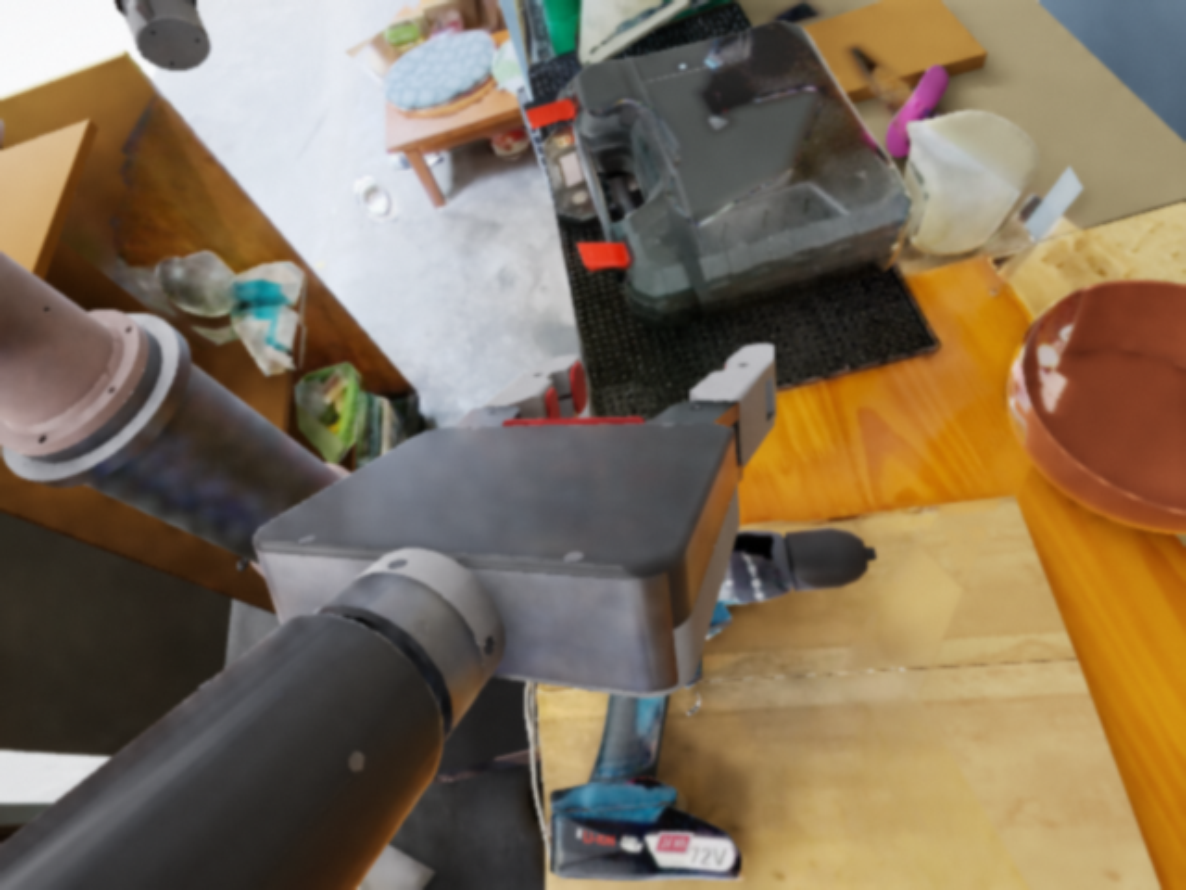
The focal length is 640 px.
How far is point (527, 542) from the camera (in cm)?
17.8
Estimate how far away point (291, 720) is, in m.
0.120
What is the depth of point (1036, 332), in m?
0.497
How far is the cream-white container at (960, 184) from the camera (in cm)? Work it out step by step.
Physical size ≈ 11.7 cm
Opposite edges: (971, 111), (971, 250)
Size in the image = 250 - 111 = 139 px
Depth = focal length · physical size / size in the image = 640 · 11.7 / 139 = 53.9 cm
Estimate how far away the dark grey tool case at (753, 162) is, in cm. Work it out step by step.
Physical size ≈ 24.8 cm
Opposite edges: (596, 210), (869, 128)
Size in the image = √((869 - 596)² + (210 - 128)²) = 285 px
Depth = focal length · physical size / size in the image = 640 · 24.8 / 285 = 55.7 cm
